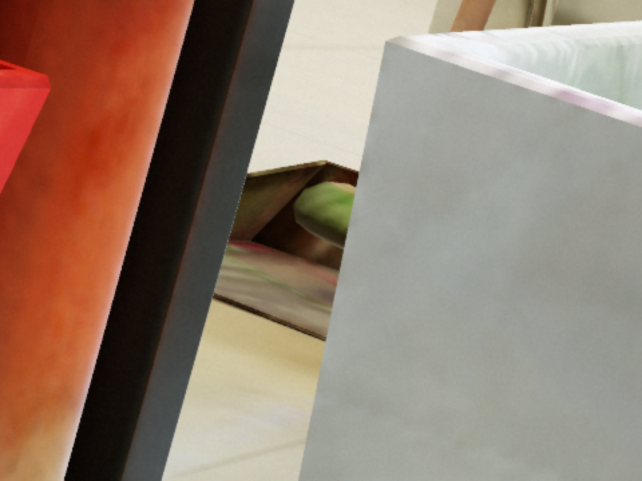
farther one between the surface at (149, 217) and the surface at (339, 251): the surface at (339, 251)
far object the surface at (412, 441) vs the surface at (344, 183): the surface at (344, 183)
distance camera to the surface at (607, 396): 1.3 m
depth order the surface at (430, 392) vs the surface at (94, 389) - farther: the surface at (430, 392)
